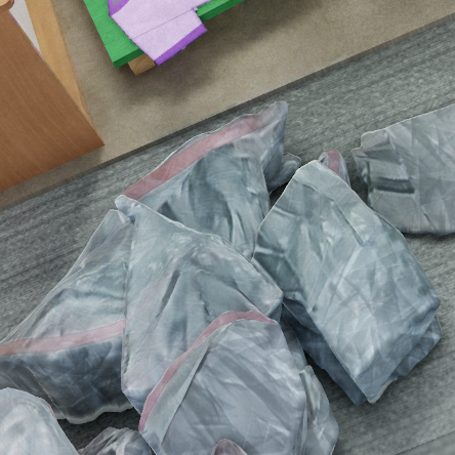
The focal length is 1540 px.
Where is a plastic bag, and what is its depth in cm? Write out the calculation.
Position in the image: (222, 389)
Edges: (140, 433), (305, 394)
Size in the image = sqrt((305 - 140)^2 + (433 - 394)^2) = 170 px
Real size ≈ 24.3 cm
Depth = focal length * real size / size in the image = 1540 * 24.3 / 170 = 220.1 cm
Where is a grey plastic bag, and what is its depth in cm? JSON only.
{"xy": [7, 450], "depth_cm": 214.0}
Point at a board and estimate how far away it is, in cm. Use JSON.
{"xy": [120, 40], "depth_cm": 269.7}
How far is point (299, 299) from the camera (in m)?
2.313
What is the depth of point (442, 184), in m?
2.493
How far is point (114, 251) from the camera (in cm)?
243.7
